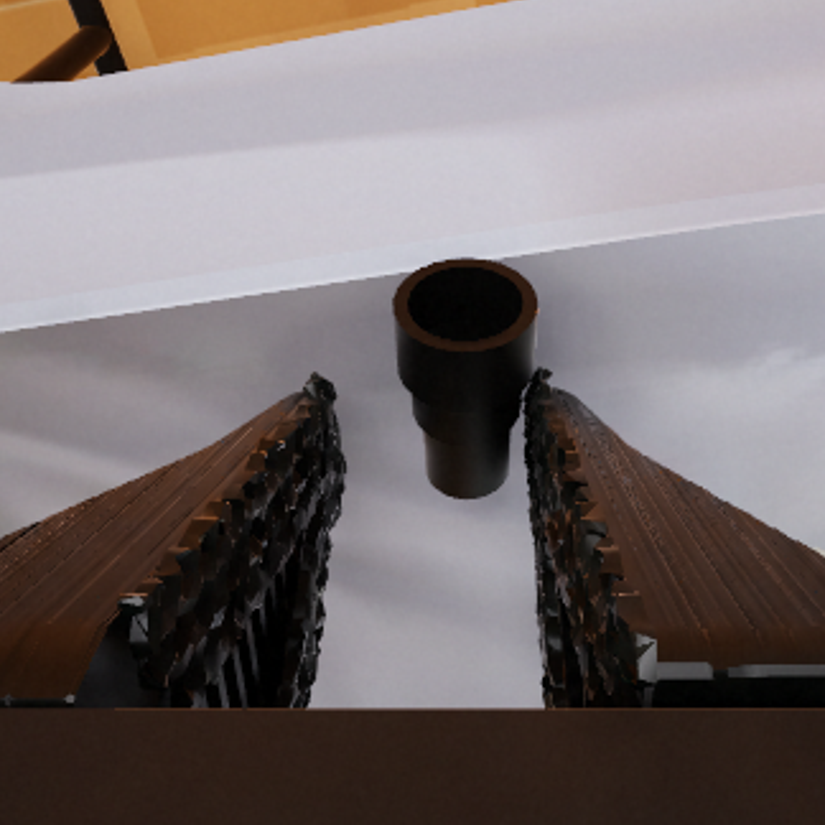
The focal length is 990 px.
I need the length of the black stepped cylinder at <436, 309>. Round it. Answer: 3 centimetres
Please check if the black stepped cylinder at <436, 309>'s width goes beyond 3.9 centimetres. (Y/N) Answer: N
The black stepped cylinder at <436, 309> — depth? Round it. Answer: 13 centimetres
